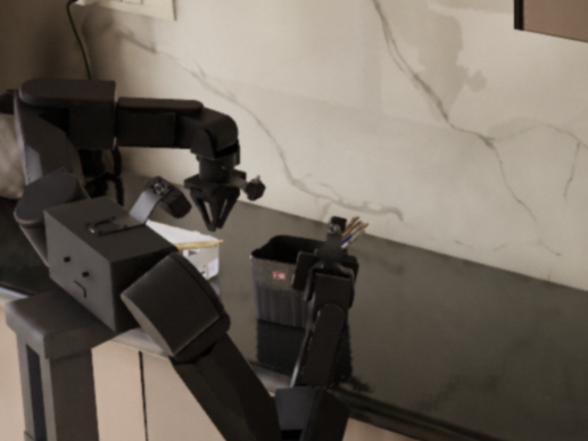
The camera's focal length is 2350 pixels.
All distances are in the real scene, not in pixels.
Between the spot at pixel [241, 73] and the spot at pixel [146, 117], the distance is 43 cm.
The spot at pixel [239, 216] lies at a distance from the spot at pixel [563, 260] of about 70 cm.
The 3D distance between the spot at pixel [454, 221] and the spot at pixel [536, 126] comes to 28 cm.
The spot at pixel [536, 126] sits 407 cm from the camera.
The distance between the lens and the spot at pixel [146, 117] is 409 cm.
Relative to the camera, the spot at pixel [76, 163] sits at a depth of 393 cm.
